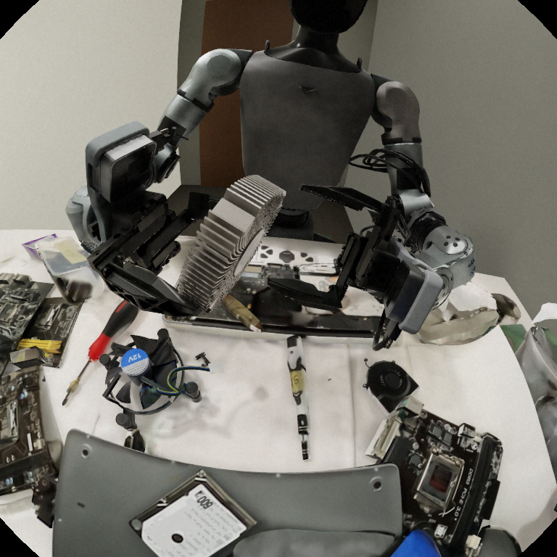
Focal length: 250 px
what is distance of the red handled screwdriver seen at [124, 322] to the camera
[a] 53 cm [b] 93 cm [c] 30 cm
[c] 30 cm
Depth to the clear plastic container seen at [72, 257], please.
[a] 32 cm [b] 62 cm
[a] 32 cm
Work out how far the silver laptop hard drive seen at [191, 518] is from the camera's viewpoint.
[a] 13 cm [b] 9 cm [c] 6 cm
[a] 13 cm
